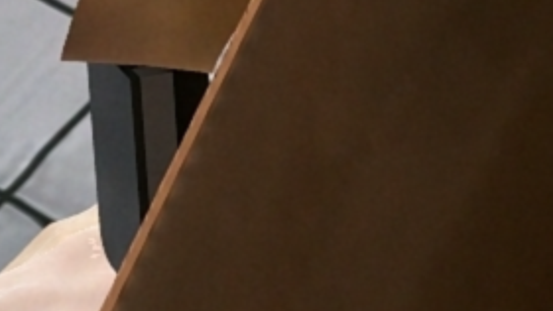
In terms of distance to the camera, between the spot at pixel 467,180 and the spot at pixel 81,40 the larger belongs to the spot at pixel 467,180.
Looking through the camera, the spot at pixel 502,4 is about 406 mm away.
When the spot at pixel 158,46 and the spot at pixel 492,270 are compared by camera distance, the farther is the spot at pixel 492,270.
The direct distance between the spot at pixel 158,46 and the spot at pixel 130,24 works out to 6 mm.
